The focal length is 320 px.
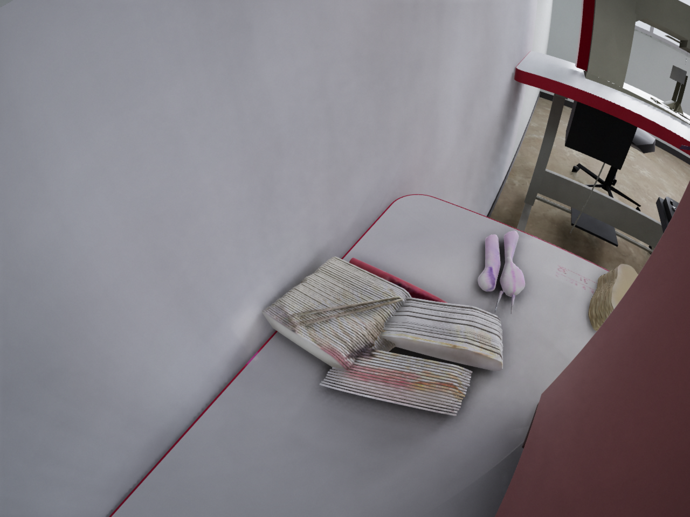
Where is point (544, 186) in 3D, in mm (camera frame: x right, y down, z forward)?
(909, -328, 1234)

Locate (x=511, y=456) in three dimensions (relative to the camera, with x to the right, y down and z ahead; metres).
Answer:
(0.113, 0.134, 0.165)

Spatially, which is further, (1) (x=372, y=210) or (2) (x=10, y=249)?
(1) (x=372, y=210)

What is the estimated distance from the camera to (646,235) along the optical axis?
0.992 meters

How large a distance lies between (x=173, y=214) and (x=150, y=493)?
205 millimetres

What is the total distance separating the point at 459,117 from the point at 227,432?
1.694 ft

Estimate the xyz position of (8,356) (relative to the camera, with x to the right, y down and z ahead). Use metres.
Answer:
(-0.145, 0.042, 0.077)

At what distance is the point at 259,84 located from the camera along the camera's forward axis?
0.482 feet

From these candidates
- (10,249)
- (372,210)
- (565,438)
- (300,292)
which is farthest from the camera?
(372,210)

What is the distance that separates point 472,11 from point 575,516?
1.778ft

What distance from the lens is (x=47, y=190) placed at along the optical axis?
81 millimetres

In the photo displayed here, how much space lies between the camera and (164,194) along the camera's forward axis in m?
0.130

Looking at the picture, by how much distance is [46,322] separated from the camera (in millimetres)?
93

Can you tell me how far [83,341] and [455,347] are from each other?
215 millimetres

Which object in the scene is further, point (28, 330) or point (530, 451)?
point (530, 451)

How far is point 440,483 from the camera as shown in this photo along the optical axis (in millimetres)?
162

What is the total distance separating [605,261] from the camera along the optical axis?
3.952 feet

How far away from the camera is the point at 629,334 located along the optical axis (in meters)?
0.090

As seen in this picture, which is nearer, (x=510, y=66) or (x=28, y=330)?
(x=28, y=330)

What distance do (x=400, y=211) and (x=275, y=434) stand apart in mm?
249

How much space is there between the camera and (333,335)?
0.210 meters

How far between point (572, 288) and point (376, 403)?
0.211 m

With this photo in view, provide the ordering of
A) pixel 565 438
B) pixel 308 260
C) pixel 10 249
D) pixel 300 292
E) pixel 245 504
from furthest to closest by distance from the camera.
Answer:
pixel 308 260, pixel 300 292, pixel 245 504, pixel 565 438, pixel 10 249
